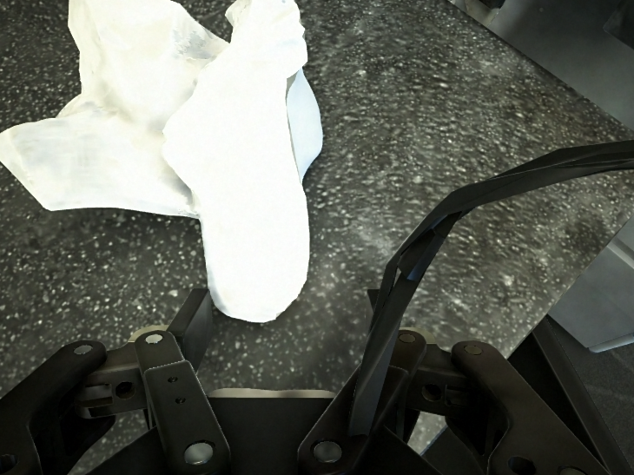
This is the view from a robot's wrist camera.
Input: Is the separation between the spot at (33, 405) and the camera under 70 millimeters? Reply YES or NO.
Output: NO
Input: depth of the spot at (429, 144)
Output: Roughly 279 millimeters
Input: What's farther from the viewpoint: the spot at (338, 40) or the spot at (194, 63)?
Output: The spot at (338, 40)
Input: How far apart are the spot at (144, 16) and the spot at (194, 63) in real space, point to point?
Output: Roughly 28 millimeters
Input: What is the distance between the camera and the spot at (144, 16)?
Output: Roughly 208 millimeters
Input: Give me the range from the camera to the spot at (379, 44).
Output: Roughly 309 millimeters
Input: Is the spot at (439, 141) out past 100 millimeters from the camera? Reply YES or NO.
Output: YES
